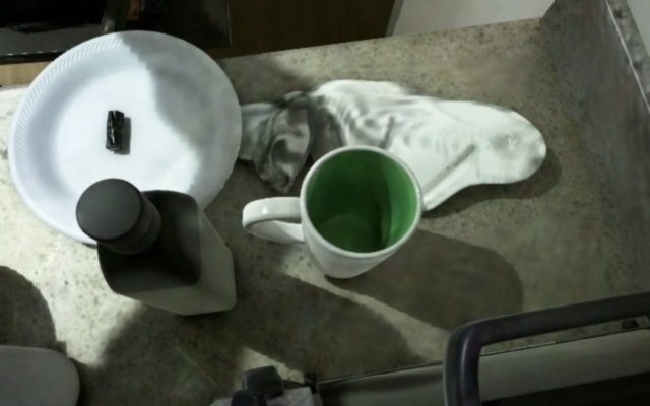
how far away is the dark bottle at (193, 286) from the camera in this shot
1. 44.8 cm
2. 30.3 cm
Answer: 2
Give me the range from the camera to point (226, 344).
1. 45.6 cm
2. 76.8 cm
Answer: 1
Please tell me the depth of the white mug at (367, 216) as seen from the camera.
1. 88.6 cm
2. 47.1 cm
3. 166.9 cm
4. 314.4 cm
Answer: 2
